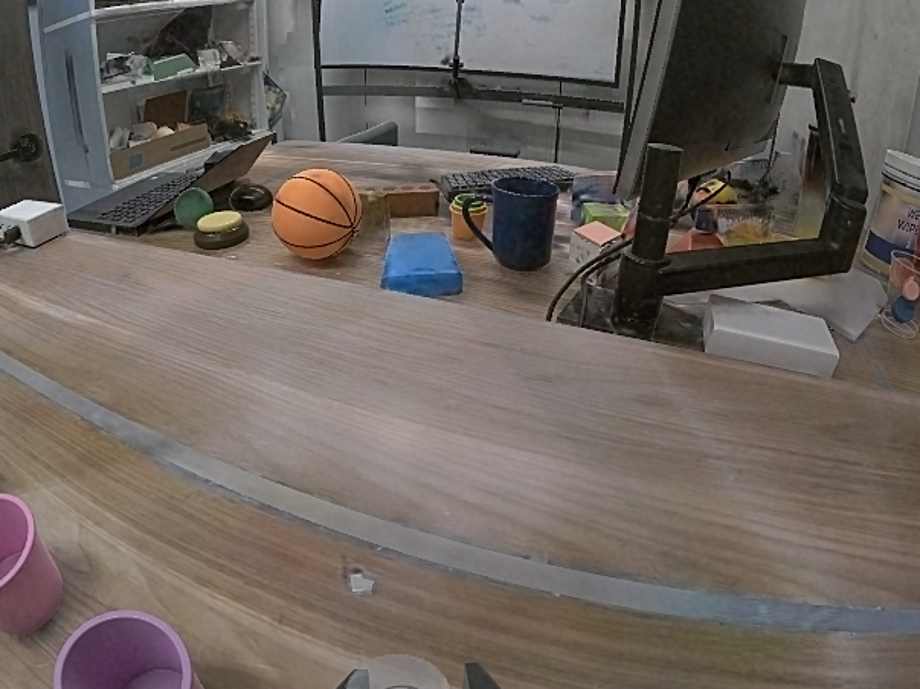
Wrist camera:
pointing at the purple stacking cup at (98, 666): required horizontal and vertical move
142 millimeters to the left and 81 millimeters down.
What is the projected distance from the fingertips to the pink stacking cup at (11, 576) along the approach direction?
Around 81 millimeters forward.
What is the remaining forward travel for the fingers to reach the purple stacking cup at (98, 666)?
Around 68 millimeters forward.
Give me the side offset to the pink stacking cup at (11, 576), measured from the fingertips.
About 196 millimeters to the left.
